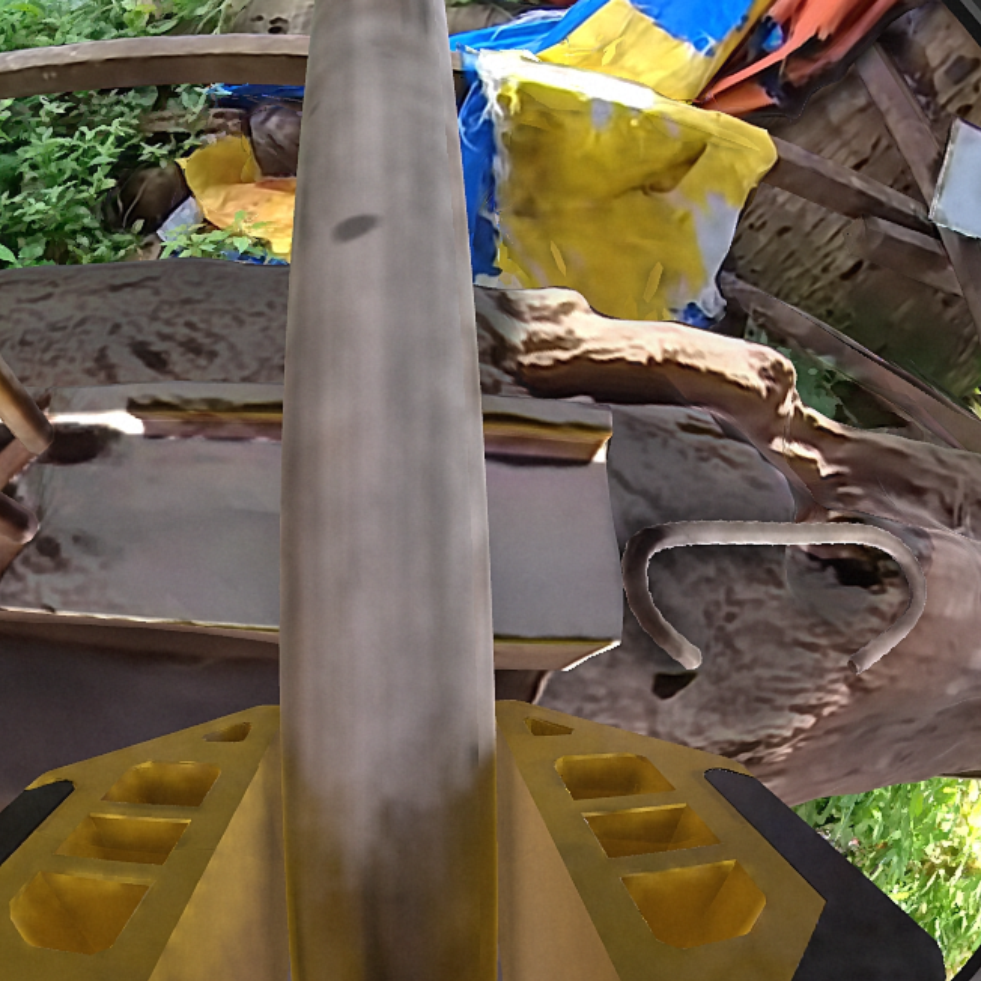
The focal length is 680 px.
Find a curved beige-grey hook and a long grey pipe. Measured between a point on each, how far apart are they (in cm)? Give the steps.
Curved beige-grey hook: at (801, 533), depth ≈ 21.1 cm
Long grey pipe: at (369, 208), depth ≈ 8.2 cm
Offset across the image ≈ 14.9 cm
Depth offset = 21.1 − 8.2 = 12.9 cm
Straight-line distance = √(offset across the image² + depth offset²) = √(14.9² + 12.9²) = 19.7 cm
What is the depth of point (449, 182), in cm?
8.8
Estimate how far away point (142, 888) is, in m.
0.050
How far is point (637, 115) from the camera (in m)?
0.506
